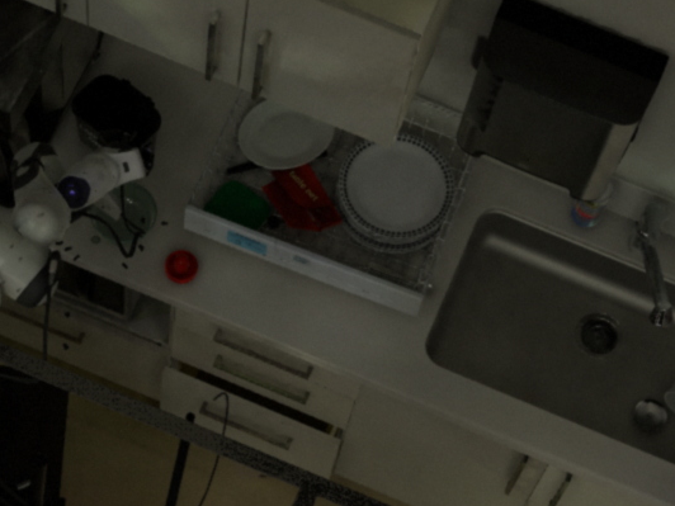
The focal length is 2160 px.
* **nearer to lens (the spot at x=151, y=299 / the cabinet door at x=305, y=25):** the cabinet door at x=305, y=25
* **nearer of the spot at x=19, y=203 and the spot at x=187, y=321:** the spot at x=19, y=203
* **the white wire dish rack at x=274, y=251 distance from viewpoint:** 476 cm
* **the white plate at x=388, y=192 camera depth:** 489 cm
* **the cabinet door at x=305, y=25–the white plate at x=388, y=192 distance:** 80 cm
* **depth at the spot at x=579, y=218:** 493 cm
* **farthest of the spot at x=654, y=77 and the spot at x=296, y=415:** the spot at x=296, y=415
